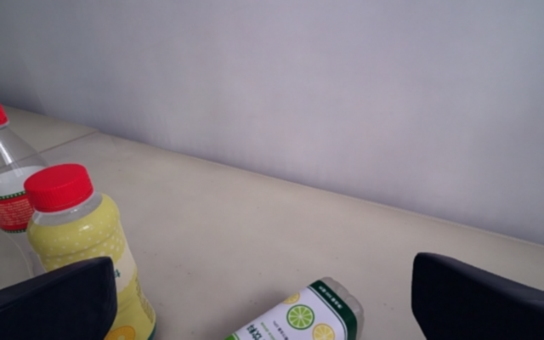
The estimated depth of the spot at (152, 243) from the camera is four hundred forty-five millimetres.
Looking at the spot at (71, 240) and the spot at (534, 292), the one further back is the spot at (71, 240).
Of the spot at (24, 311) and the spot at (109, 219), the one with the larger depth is the spot at (109, 219).
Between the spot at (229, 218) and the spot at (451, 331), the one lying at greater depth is the spot at (229, 218).
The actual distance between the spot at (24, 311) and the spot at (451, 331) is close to one hundred three millimetres.
